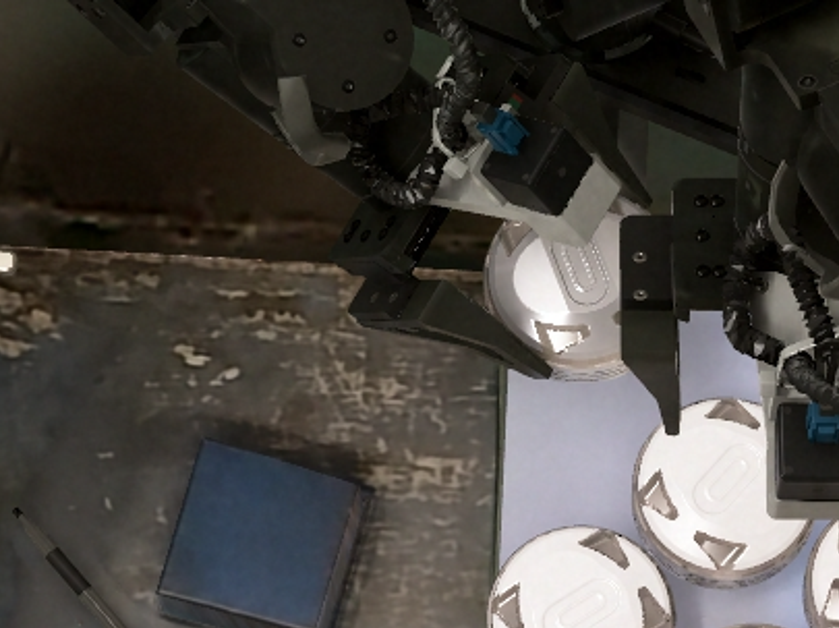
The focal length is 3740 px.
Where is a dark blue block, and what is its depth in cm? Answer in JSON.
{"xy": [245, 527], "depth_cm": 163.2}
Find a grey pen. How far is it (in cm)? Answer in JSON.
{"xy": [67, 573], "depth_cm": 165.9}
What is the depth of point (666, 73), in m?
1.71
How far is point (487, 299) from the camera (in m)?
1.59
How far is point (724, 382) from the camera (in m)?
1.69
